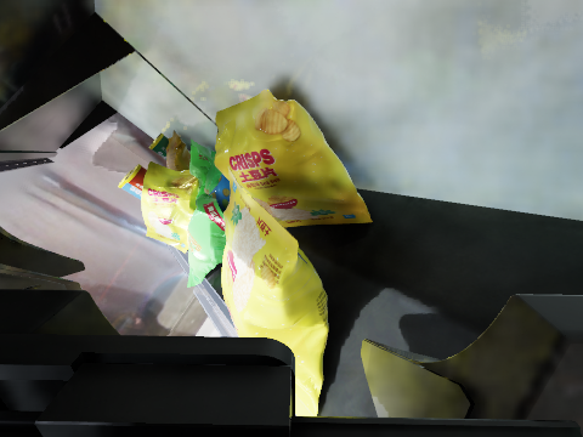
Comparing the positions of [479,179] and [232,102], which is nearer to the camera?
[479,179]

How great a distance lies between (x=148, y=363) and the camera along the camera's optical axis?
0.125 feet

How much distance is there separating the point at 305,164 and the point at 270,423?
310 mm

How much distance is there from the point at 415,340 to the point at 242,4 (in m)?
0.34

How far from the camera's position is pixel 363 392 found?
0.855 feet

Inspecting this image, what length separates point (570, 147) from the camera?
177mm

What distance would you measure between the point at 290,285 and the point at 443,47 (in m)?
0.19

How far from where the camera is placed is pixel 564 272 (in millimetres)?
212

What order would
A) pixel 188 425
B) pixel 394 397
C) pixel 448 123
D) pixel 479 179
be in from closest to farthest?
1. pixel 188 425
2. pixel 394 397
3. pixel 448 123
4. pixel 479 179

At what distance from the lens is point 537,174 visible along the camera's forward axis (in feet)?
0.69

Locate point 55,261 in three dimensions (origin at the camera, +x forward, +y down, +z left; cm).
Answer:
(34.9, 5.5, 30.0)

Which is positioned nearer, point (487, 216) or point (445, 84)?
point (445, 84)

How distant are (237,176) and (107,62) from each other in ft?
0.99

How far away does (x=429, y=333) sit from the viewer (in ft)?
0.82

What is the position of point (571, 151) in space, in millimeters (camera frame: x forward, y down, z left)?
(179, -45, -189)

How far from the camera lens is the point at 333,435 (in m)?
0.04

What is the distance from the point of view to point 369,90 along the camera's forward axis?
236 millimetres
